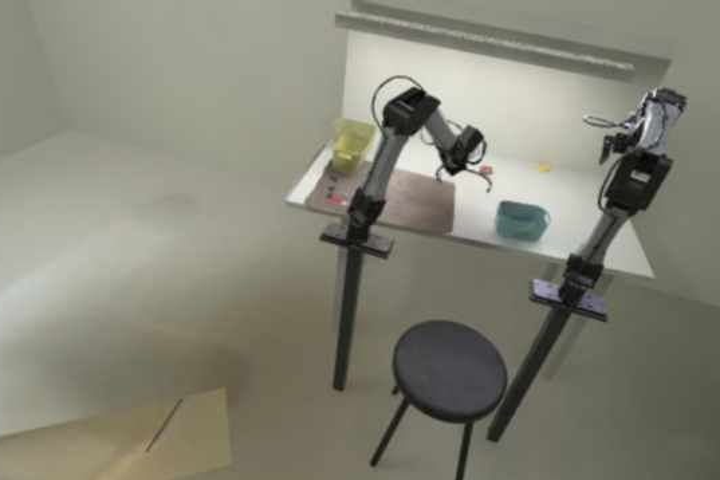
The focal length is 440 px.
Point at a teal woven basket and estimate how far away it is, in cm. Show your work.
Location: (519, 223)
Endpoints: (494, 217), (546, 226)
Size in the image = √((546 − 494)² + (226 − 217)²) = 53 px
Actual size ≈ 16.1 cm
Distance from the camera = focal length × actual size ÷ size in the image = 440 × 16.1 ÷ 53 = 133.7 cm
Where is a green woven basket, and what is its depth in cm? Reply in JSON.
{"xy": [343, 124], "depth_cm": 181.4}
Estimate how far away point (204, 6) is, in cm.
231.7
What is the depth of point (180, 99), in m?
2.684
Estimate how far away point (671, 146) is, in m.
2.110
